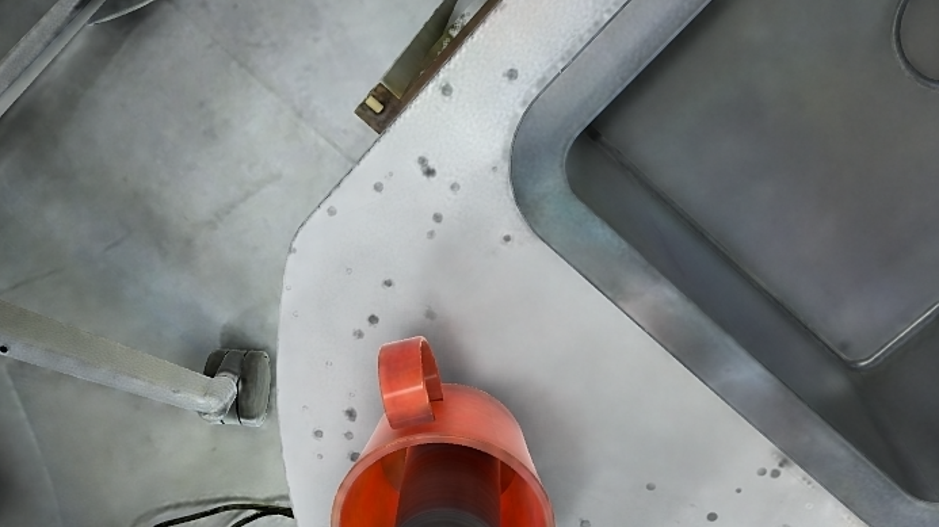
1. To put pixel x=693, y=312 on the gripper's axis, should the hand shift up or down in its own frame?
down
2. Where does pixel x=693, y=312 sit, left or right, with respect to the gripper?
right
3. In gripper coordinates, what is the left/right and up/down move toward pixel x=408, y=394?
left by 6 mm and down by 43 mm
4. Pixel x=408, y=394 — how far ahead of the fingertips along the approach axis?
139 mm
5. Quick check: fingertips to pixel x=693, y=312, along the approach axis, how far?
163 mm
